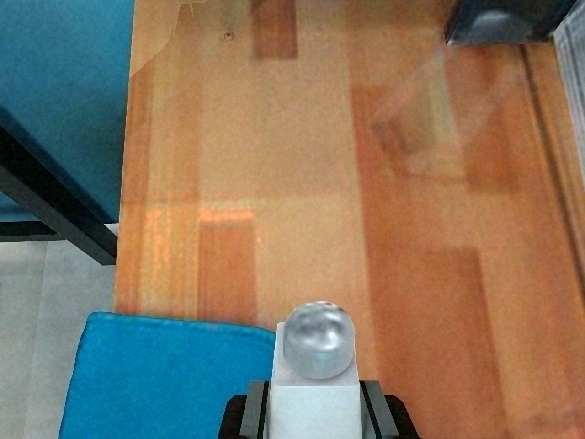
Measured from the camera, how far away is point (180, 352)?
249mm

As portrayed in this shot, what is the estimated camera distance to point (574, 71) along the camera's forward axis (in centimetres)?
29.3

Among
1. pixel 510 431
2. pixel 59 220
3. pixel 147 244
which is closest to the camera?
pixel 510 431

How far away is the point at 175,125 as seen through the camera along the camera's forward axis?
297 mm

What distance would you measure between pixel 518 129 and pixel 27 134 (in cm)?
46.9

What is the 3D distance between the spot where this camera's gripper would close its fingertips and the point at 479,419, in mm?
109

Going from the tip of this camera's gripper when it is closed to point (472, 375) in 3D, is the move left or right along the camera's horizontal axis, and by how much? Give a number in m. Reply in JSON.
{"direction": "right", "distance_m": 0.080}

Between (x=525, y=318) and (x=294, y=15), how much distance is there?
221 millimetres

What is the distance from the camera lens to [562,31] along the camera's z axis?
0.306 metres

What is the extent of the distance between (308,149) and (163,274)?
0.342 ft

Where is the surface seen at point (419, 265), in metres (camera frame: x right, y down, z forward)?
(0.066, 0.024, 0.269)

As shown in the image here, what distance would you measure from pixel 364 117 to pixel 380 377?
0.144 meters

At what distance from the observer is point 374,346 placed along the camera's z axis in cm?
25.5

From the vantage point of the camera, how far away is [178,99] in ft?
0.993

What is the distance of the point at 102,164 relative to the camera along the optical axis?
60.5 cm

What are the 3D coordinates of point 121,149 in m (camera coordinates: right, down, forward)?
(-0.189, -0.078, 0.571)

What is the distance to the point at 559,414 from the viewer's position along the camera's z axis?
0.244 m

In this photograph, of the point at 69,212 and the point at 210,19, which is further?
the point at 69,212

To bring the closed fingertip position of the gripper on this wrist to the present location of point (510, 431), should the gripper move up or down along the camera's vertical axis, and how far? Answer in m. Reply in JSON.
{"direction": "down", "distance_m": 0.033}

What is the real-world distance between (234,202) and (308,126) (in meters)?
0.062

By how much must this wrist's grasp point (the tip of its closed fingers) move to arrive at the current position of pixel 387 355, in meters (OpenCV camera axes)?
(0.039, 0.000, 0.078)

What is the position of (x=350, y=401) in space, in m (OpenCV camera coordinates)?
(0.018, 0.056, 0.158)

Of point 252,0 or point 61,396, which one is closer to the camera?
point 252,0

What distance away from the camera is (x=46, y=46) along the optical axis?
16.03 inches

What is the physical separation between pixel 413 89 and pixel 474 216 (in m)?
0.084

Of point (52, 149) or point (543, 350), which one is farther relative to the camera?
point (52, 149)

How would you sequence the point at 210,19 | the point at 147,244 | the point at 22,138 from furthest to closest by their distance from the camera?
1. the point at 22,138
2. the point at 210,19
3. the point at 147,244
